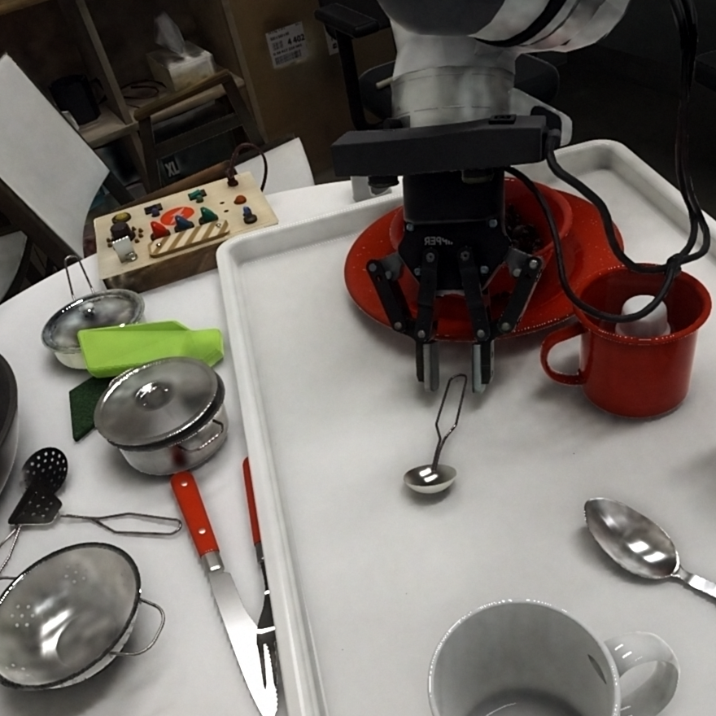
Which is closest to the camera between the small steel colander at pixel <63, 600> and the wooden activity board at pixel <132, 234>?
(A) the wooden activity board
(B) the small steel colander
(B) the small steel colander
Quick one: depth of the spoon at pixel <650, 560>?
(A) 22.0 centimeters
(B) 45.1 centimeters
(B) 45.1 centimeters
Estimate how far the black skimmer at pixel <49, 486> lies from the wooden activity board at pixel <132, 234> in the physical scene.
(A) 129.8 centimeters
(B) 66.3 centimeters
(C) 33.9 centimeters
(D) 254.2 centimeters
(C) 33.9 centimeters
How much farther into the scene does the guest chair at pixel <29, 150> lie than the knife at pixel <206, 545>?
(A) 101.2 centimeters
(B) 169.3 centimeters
(A) 101.2 centimeters
